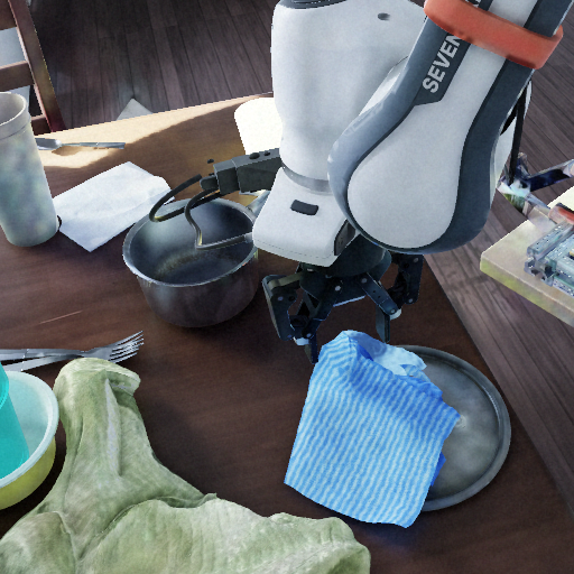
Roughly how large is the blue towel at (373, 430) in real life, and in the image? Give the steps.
Actual size ~ 16.8 cm
Endpoints: (343, 514), (403, 348)
Size in the image = sqrt((403 - 343)**2 + (514 - 348)**2) = 177 px
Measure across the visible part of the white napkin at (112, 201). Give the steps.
Actual size ~ 15.8 cm
Endpoints: (60, 231), (156, 176)
Size in the image = sqrt((156 - 60)**2 + (231 - 176)**2) = 111 px
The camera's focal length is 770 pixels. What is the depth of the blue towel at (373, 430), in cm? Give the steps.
Depth = focal length * actual size / size in the image = 770 * 16.8 / 177 = 73.1 cm
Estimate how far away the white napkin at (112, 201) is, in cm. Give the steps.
Depth = focal length * actual size / size in the image = 770 * 15.8 / 111 = 109.6 cm
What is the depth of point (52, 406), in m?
0.72
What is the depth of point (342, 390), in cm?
71.9
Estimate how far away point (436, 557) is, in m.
0.64
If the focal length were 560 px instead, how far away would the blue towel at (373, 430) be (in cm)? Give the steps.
Depth = focal length * actual size / size in the image = 560 * 16.8 / 177 = 53.2 cm
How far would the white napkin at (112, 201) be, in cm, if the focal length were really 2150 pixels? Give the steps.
Depth = focal length * actual size / size in the image = 2150 * 15.8 / 111 = 306.0 cm
